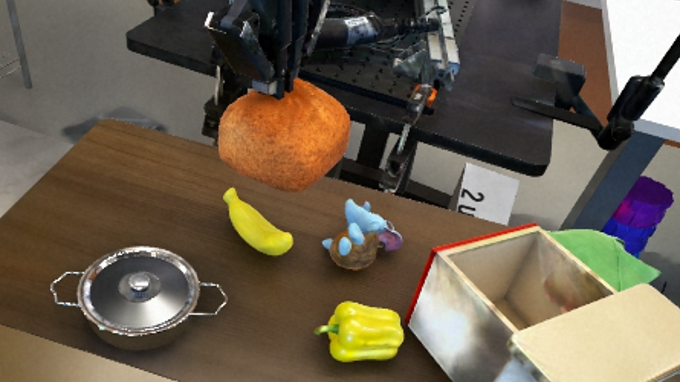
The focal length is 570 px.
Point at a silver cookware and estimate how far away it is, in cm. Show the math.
Location: (150, 297)
Edge pixels: (82, 291), (193, 291)
Size in the image = 193 - 82 = 111 px
Physical size: about 9.0 cm
Distance = focal length * physical size / size in the image = 570 * 9.0 / 111 = 46.2 cm
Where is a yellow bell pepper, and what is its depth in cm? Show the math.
Location: (370, 341)
Edge pixels: (313, 331), (403, 331)
Size in the image = 403 - 313 = 90 px
Physical size: about 7.4 cm
Distance = focal length * physical size / size in the image = 570 * 7.4 / 90 = 46.9 cm
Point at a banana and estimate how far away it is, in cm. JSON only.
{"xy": [274, 245], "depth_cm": 53.1}
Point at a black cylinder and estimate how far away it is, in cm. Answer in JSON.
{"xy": [344, 32], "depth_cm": 77.9}
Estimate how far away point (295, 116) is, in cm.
44.7
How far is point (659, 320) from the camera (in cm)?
41.1
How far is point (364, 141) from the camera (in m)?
1.757
